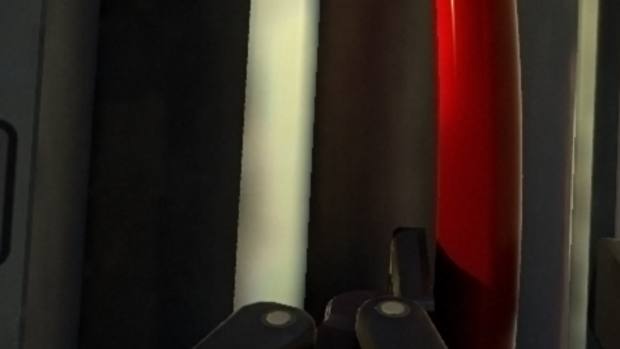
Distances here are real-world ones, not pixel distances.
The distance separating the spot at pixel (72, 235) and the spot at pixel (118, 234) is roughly 10.4 cm.
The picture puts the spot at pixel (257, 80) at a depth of 16.1 cm.
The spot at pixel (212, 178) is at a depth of 54.2 cm.
